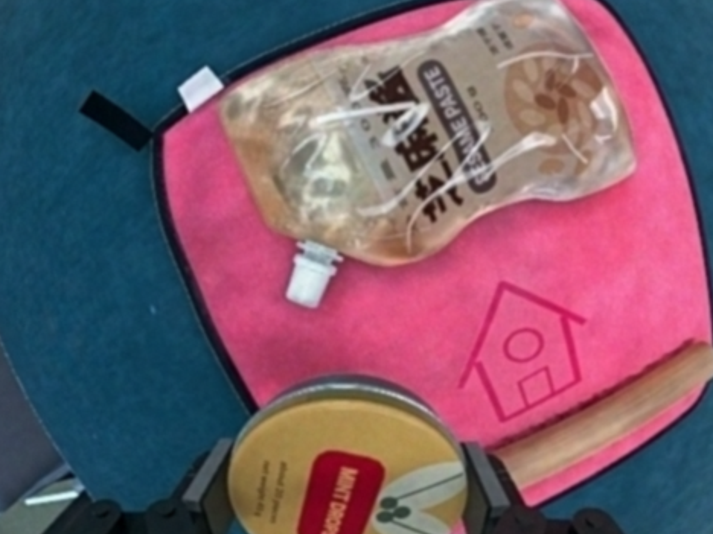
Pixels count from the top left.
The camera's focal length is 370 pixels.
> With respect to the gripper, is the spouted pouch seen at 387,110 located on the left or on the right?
Right
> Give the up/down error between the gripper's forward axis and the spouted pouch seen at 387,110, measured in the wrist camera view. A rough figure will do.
Up: 13cm
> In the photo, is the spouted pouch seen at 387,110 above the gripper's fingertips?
Yes
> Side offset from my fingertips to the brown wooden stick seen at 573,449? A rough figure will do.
Right: 11cm
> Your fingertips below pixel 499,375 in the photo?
Yes
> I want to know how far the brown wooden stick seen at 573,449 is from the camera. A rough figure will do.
16cm
